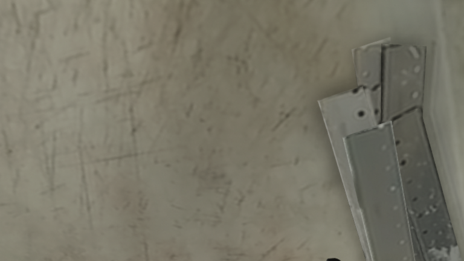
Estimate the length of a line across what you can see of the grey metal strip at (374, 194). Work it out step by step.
Physical size ≈ 1.5 cm
Opposite edges: (357, 198), (403, 190)
Size in the image = √((403 − 357)² + (198 − 190)²) = 47 px
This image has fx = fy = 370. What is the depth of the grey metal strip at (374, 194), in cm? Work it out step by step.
Depth = focal length × physical size / size in the image = 370 × 1.5 / 47 = 11.8 cm
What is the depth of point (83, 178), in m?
0.124
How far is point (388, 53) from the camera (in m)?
0.105
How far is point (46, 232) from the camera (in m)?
0.133
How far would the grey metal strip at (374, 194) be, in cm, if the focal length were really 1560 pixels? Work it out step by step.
Depth = focal length × physical size / size in the image = 1560 × 1.5 / 47 = 49.8 cm
